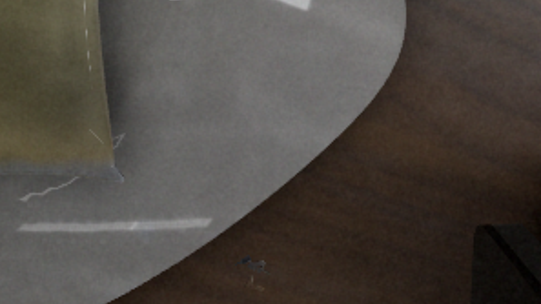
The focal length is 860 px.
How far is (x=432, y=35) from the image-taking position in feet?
0.891

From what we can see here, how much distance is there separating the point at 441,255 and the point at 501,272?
6.45 inches

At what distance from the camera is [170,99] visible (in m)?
0.246

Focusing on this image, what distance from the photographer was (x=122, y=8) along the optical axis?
0.234 m

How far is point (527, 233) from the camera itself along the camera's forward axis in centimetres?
13.8

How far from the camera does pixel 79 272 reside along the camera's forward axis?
0.269 meters

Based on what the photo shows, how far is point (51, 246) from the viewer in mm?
262

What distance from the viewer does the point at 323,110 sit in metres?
0.264

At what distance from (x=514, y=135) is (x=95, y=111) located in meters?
0.138

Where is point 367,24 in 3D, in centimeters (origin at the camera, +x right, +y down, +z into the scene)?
(2.9, -3.8, 25.9)

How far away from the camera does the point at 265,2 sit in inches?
9.58

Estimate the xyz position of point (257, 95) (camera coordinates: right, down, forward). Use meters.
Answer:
(-0.004, -0.017, 0.253)

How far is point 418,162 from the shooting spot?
0.931 feet

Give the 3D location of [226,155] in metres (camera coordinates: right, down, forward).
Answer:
(-0.013, 0.001, 0.259)

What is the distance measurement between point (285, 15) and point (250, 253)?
85mm
